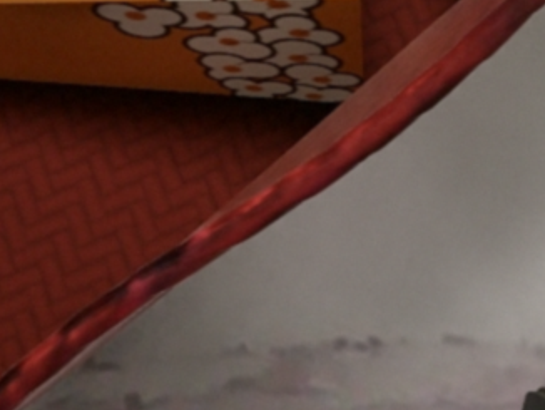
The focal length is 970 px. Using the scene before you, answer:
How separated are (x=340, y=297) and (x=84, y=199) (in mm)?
95

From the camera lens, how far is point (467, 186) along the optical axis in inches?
13.46

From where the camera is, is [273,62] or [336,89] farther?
[336,89]

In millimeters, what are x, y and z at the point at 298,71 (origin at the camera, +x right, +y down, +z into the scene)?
(8, -43, 312)

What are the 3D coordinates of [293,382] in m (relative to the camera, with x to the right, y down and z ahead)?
(0.007, 0.060, 0.330)

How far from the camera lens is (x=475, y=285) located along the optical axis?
336mm

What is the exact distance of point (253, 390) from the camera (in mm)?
330

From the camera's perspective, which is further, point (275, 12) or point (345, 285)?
point (345, 285)

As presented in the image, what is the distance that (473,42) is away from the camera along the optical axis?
17.4 cm

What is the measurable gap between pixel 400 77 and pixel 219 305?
160mm

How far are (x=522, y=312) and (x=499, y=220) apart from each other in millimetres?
32

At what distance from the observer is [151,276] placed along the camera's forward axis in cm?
16.6

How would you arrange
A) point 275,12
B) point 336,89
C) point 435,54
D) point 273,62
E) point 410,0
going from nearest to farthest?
point 435,54
point 275,12
point 273,62
point 336,89
point 410,0

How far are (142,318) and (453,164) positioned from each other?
121 mm

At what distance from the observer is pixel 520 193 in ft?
1.12

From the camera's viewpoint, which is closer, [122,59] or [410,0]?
[122,59]

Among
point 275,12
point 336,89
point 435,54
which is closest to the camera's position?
point 435,54

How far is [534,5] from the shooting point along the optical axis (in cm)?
17.6

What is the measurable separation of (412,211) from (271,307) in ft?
0.19

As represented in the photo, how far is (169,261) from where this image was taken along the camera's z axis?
166mm

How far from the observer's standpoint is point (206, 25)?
0.918 ft

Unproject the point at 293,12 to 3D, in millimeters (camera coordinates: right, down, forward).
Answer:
(6, -53, 266)

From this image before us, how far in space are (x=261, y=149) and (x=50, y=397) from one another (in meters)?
0.11
